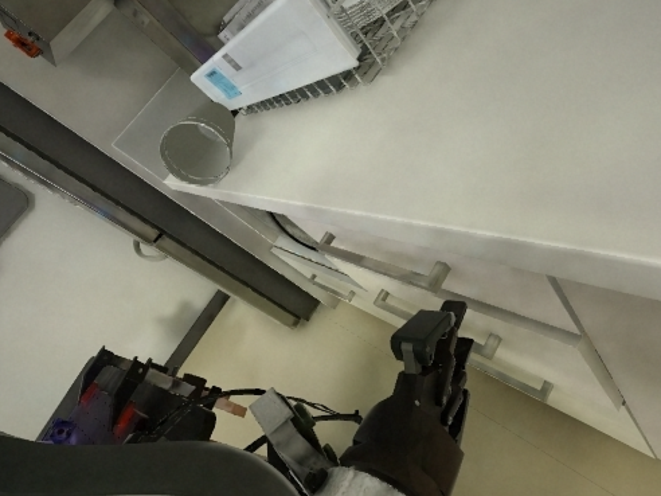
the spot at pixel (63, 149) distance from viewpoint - 1.101 m
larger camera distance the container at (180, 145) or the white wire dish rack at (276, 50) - The container
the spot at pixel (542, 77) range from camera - 0.255 m
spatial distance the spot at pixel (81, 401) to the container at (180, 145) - 0.518 m
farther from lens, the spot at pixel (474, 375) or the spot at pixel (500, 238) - The spot at pixel (474, 375)
